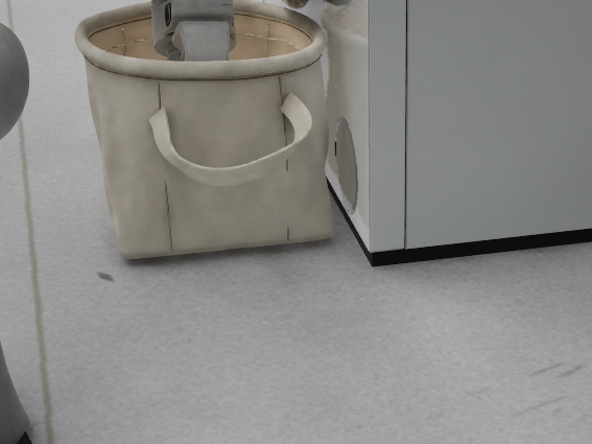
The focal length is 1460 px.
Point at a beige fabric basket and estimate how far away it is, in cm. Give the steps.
Location: (225, 124)
Edges: (97, 134), (326, 112)
Size in pixels = sqrt((326 - 97)**2 + (134 - 112)**2) = 230 px
Real size ~ 24.0 cm
Depth = focal length * real size / size in pixels = 1460 * 24.0 / 230 = 152.3 cm
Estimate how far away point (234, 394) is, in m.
1.307
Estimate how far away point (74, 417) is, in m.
1.274
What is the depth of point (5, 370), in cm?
121.2
